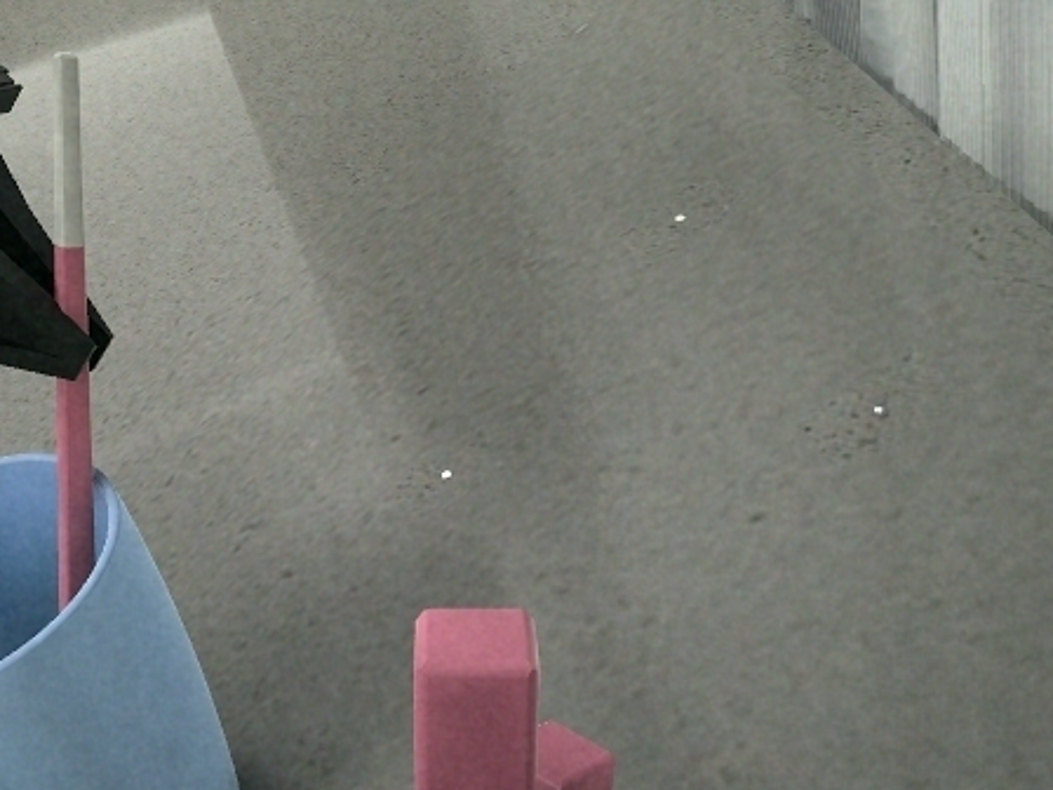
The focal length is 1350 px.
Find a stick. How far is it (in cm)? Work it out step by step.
Location: (66, 118)
Endpoints: (67, 52), (71, 317)
Size in pixels = sqrt((71 - 67)^2 + (317 - 52)^2) = 265 px
Actual size: about 5.6 cm
Distance = focal length * actual size / size in pixels = 1350 * 5.6 / 265 = 28.5 cm
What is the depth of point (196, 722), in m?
0.333
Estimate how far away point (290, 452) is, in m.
0.483
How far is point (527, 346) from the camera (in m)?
0.492
